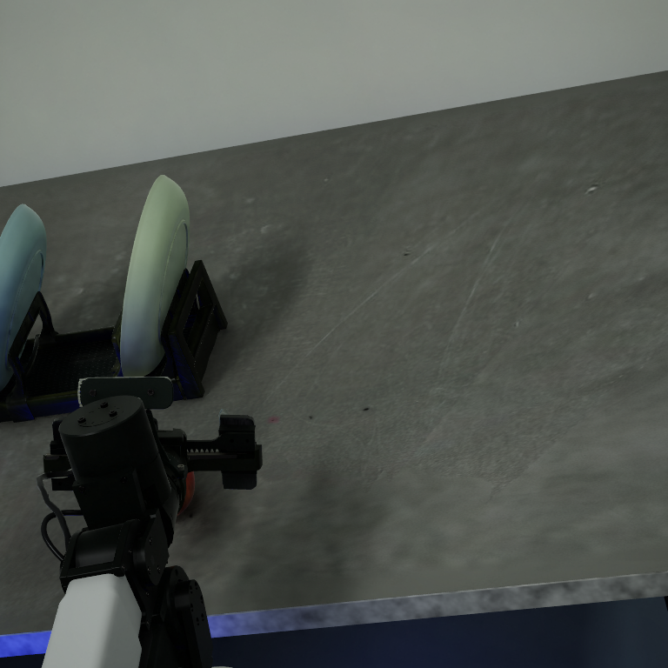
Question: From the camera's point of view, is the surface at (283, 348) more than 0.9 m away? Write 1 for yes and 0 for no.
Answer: 1

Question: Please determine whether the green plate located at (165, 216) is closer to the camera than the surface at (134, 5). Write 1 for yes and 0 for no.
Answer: 1

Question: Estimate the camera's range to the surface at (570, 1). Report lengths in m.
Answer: 2.02 m.

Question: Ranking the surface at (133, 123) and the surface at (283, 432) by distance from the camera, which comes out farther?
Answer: The surface at (133, 123).

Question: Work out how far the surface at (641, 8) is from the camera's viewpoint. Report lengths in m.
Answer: 2.01 m.

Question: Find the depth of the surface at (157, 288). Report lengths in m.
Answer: 1.73 m.

